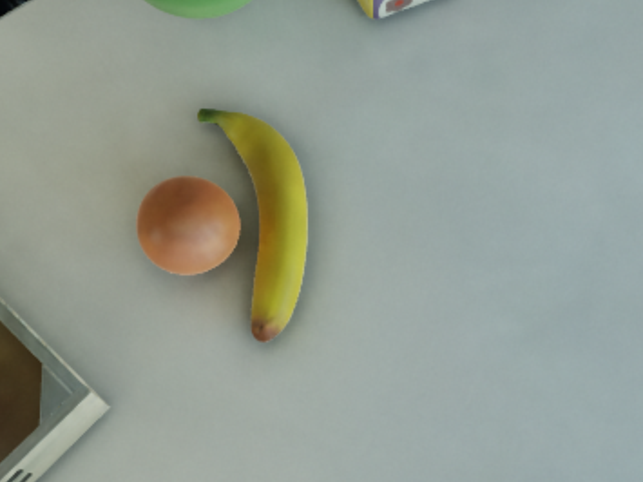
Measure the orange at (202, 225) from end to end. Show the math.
True span ≈ 7.1 cm
Endpoints: (136, 225), (240, 225)
Span in pixels = 240 - 136 = 104 px
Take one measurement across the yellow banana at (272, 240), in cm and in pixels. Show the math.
True span ≈ 15.8 cm
Endpoints: (241, 112), (291, 313)
Span in pixels = √((291 - 241)² + (313 - 112)²) = 207 px
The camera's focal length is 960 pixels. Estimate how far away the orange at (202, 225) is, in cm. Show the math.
Depth = focal length · true span / span in pixels = 960 · 7.1 / 104 = 65.5 cm
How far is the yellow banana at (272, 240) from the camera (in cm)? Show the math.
Depth = focal length · true span / span in pixels = 960 · 15.8 / 207 = 73.3 cm
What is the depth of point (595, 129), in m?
0.77
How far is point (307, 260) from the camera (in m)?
0.72
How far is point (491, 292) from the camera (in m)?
0.71
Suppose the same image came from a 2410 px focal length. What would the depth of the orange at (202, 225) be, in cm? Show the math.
Depth = focal length · true span / span in pixels = 2410 · 7.1 / 104 = 164.5 cm
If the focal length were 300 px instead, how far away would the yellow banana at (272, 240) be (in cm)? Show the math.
Depth = focal length · true span / span in pixels = 300 · 15.8 / 207 = 22.9 cm
